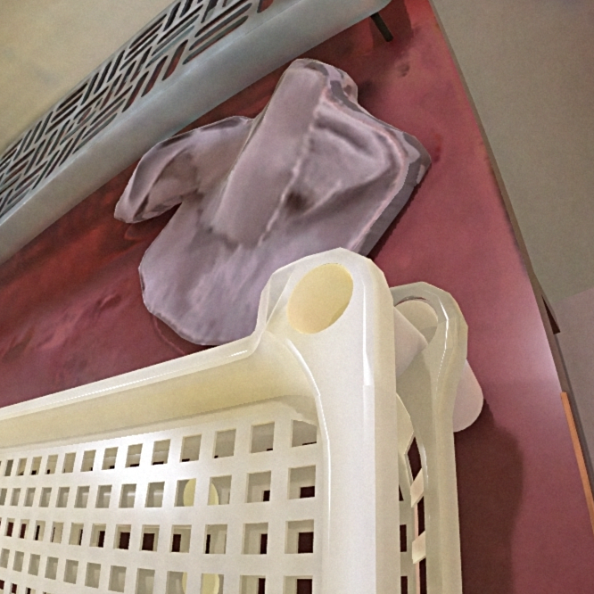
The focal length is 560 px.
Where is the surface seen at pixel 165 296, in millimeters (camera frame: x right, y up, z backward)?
(-66, 0, -277)

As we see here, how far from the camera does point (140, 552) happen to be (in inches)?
6.66

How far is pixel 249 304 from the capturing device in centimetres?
23.5

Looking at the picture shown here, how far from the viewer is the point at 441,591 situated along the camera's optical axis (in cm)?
9.9

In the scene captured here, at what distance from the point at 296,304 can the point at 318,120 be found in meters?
0.139

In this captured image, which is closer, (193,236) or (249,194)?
(249,194)

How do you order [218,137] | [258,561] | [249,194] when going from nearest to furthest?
[258,561], [249,194], [218,137]

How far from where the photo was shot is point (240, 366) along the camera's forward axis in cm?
16.2

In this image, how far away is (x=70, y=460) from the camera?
25.8cm

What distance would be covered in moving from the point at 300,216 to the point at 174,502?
130 mm

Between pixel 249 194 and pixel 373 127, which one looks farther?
pixel 249 194

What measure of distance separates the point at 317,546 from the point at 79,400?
11.5 cm

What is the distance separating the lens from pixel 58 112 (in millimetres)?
534

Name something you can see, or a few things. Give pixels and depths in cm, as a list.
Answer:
- mauve cloth (343,160): 23.8 cm
- cream basket (349,351): 10.7 cm

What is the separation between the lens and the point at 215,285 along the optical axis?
26.0cm

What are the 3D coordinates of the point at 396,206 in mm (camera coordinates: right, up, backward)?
(41, 37, -228)

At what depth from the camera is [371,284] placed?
11.2 cm

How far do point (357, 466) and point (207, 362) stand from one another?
83 mm
